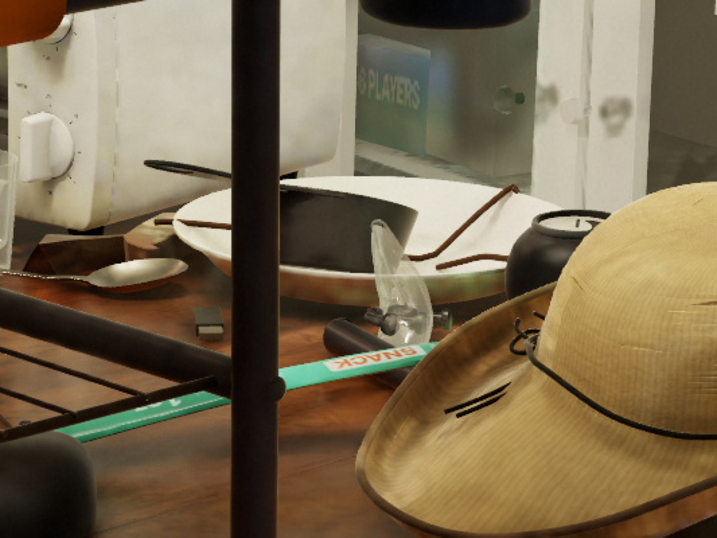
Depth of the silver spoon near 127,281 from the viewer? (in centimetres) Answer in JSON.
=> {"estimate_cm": 173}
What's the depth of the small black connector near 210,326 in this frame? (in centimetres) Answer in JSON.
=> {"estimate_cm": 164}
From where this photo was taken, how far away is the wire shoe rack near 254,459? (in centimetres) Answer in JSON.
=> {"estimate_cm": 107}
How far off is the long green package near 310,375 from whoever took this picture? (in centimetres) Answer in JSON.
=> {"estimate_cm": 146}
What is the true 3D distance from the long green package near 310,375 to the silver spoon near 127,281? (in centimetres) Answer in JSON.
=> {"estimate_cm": 29}
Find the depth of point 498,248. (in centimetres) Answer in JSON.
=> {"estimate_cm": 180}
